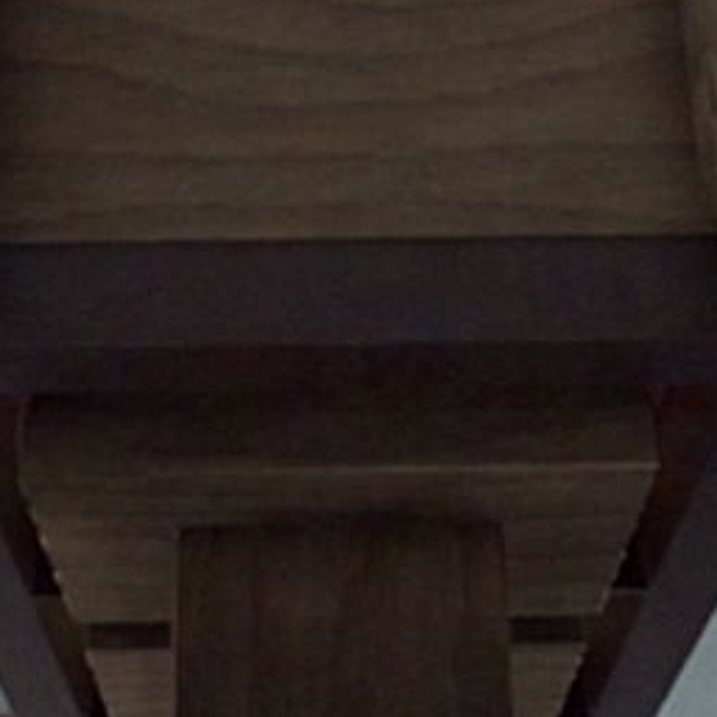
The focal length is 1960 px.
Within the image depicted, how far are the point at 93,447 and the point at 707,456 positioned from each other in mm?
40

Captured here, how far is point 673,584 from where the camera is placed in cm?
15.3

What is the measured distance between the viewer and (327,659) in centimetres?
12.7

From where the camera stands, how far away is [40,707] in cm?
18.2

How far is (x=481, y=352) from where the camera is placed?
0.115 meters

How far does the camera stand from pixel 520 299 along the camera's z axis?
4.53 inches

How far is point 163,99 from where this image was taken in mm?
121

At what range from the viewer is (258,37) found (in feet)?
0.403

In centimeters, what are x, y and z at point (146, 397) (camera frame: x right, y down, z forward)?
(-1.4, 0.2, 12.5)

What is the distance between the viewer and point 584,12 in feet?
0.406

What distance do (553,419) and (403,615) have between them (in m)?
0.016

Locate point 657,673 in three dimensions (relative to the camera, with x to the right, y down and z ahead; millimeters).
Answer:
(27, 28, 175)

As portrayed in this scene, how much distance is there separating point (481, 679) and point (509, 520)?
11mm

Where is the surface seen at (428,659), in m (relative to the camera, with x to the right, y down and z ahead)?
(0.005, 0.019, 0.127)

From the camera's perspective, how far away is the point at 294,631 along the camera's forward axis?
0.418 feet
